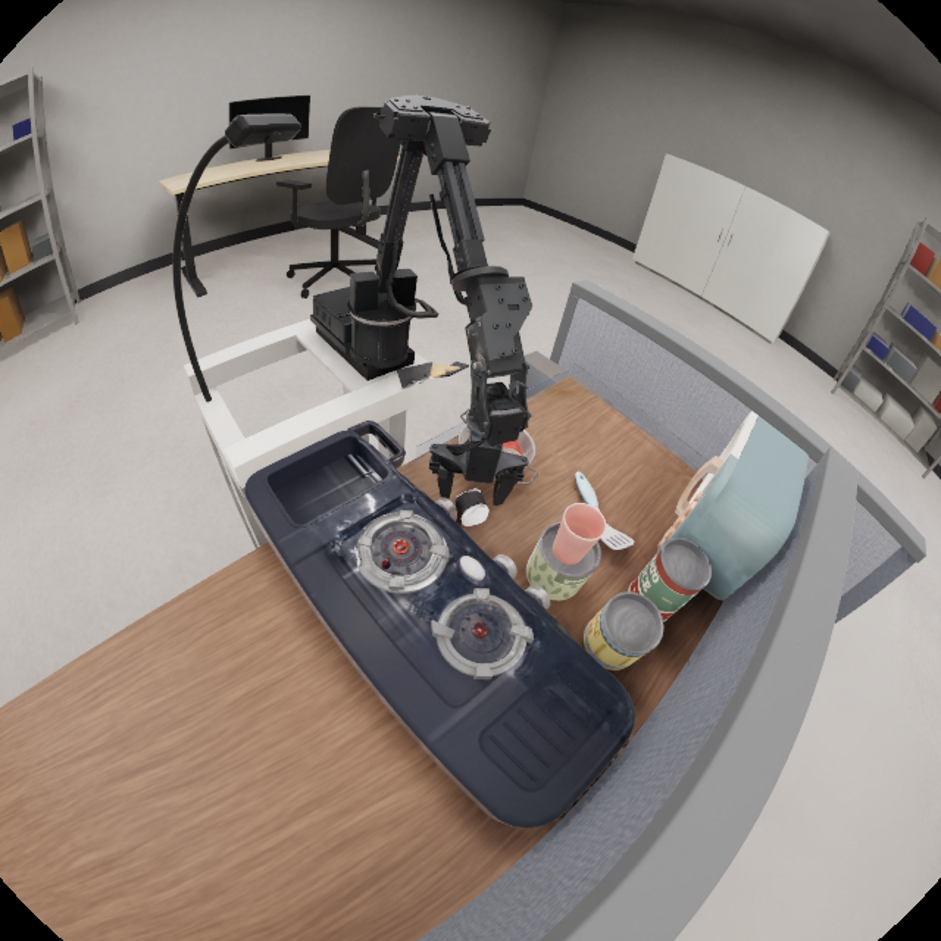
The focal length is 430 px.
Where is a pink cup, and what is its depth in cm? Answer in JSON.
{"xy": [584, 534], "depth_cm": 41.4}
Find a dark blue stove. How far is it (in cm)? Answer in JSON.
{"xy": [469, 630], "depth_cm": 34.6}
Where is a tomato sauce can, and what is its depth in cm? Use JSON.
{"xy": [671, 593], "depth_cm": 37.7}
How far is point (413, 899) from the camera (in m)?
0.216
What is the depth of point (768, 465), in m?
0.397
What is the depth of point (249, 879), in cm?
19.8
